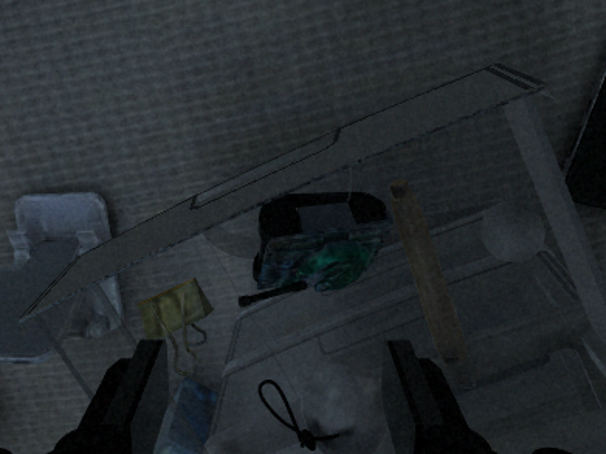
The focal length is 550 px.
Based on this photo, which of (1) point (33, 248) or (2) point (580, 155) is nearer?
(2) point (580, 155)

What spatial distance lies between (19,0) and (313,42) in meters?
0.195

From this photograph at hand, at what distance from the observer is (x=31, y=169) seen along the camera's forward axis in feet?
1.262

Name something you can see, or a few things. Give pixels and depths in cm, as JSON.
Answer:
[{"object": "wooden stick", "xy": [448, 321], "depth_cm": 25.2}, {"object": "white ball", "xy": [515, 242], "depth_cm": 22.4}, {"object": "gold binder clip", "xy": [174, 309], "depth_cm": 26.2}]

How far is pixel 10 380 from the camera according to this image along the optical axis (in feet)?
1.509

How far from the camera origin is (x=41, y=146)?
37.7 cm

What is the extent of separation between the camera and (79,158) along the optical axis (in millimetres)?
380

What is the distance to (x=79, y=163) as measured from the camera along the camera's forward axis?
38.1cm

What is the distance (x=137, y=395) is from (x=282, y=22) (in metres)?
0.263

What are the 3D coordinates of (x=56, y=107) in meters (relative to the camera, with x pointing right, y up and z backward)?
(-0.170, 0.083, -0.365)

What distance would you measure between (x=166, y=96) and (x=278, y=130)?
0.079 m

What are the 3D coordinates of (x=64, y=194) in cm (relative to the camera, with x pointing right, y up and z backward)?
(-16.9, 2.5, -38.5)

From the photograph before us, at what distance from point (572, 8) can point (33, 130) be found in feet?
1.190

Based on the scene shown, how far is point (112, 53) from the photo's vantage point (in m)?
0.349

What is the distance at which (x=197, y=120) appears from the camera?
36.6 cm

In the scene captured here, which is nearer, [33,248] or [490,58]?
[490,58]

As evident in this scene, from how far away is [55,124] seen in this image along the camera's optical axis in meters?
0.370
